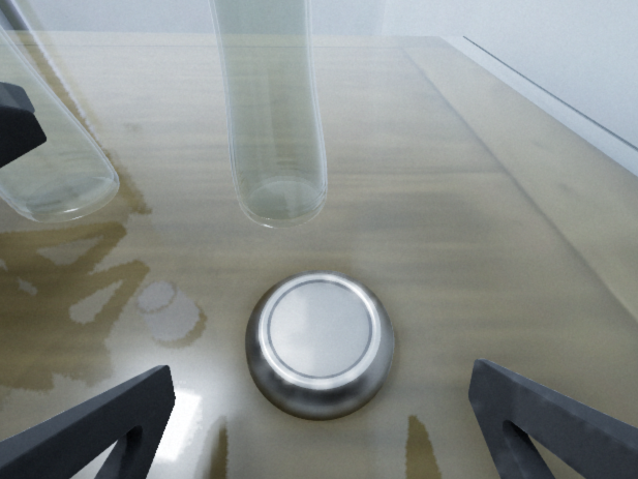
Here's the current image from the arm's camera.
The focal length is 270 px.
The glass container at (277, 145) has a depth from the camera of 12.8 cm.
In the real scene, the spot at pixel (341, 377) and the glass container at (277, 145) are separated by 10.2 cm, point to point.
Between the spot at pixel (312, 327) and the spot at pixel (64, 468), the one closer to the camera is the spot at pixel (64, 468).
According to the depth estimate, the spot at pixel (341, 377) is 9.6 cm from the camera.
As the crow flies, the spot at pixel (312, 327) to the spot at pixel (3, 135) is 16.7 cm.
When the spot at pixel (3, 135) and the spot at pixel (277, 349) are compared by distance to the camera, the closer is the spot at pixel (277, 349).
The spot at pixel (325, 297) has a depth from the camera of 12.0 cm.
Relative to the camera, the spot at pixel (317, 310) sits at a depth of 11.5 cm.
